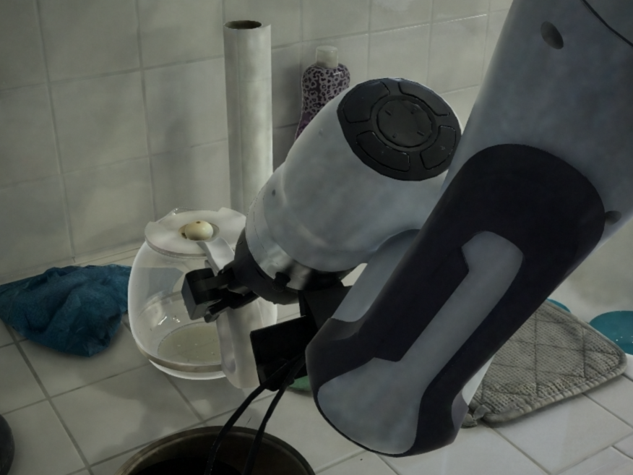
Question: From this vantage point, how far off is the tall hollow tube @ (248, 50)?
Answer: about 0.960 meters

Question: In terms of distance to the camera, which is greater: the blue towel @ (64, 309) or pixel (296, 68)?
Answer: pixel (296, 68)

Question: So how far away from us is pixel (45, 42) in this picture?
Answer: about 0.920 meters

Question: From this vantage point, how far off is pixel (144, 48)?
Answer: about 0.986 meters

